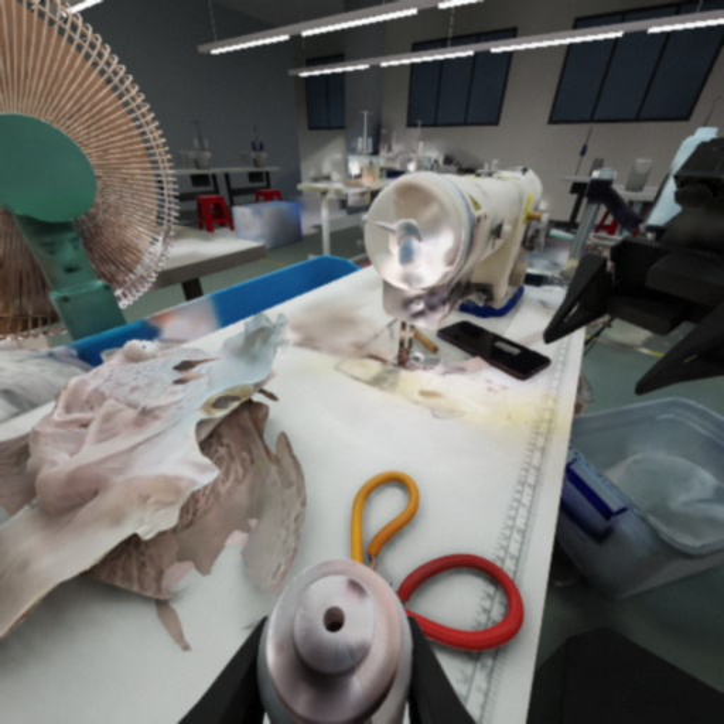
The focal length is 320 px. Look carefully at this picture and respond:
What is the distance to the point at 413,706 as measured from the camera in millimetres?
88

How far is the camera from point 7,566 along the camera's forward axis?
19.5 cm

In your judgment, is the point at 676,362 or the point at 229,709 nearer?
the point at 229,709

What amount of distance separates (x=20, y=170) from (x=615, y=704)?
1.202 m

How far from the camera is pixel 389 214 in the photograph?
0.329 meters

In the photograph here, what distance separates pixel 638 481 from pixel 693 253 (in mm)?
1113

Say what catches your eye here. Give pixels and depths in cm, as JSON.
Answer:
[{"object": "gray thread cone", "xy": [321, 639], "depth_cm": 7.8}, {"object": "white sewing machine", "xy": [429, 224], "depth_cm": 31.2}, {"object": "standing fan", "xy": [40, 195], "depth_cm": 43.5}, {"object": "crumpled pinkish fabric", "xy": [95, 477], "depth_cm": 21.8}]

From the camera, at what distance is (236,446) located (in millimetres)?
304

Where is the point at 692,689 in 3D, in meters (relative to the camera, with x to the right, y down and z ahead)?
(0.575, 0.570, 0.564)

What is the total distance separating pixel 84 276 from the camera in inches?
21.22

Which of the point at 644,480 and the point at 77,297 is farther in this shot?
the point at 644,480

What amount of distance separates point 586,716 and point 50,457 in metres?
0.842

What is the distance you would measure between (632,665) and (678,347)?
0.734 meters

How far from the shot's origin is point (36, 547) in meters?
0.201

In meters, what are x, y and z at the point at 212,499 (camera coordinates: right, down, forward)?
(-0.123, 0.113, 0.266)

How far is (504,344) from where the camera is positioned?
1.649 ft

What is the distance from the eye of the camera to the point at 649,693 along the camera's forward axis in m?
0.559

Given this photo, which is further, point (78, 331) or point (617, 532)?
point (617, 532)
